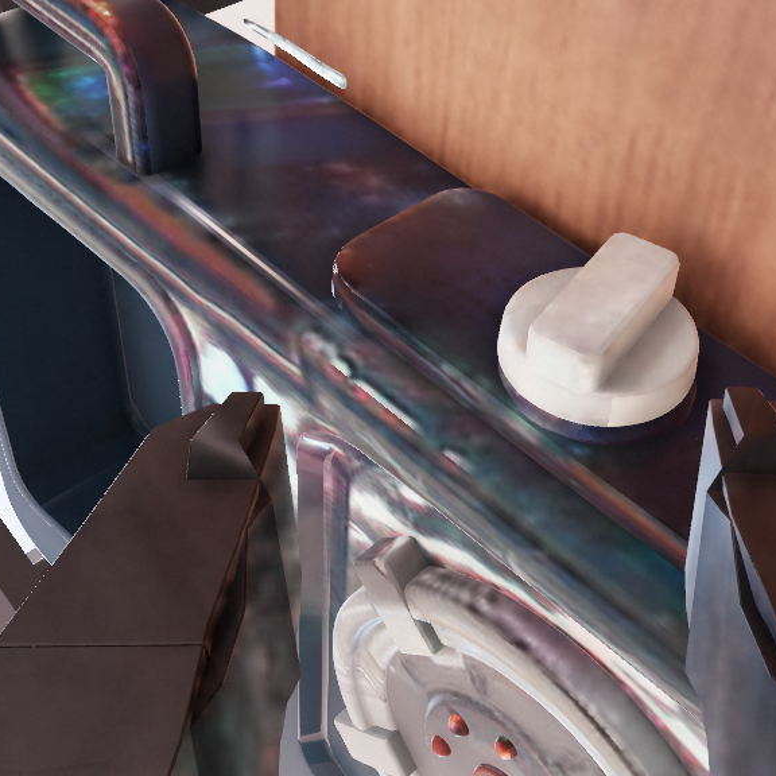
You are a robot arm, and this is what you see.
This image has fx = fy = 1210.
remaining end effector advance to the surface at (130, 318): 154 millimetres
remaining end effector advance to the surface at (496, 751): 29 millimetres
remaining end effector advance to the surface at (488, 274): 65 millimetres
the surface at (130, 318) lateral side vs the fingertips: left
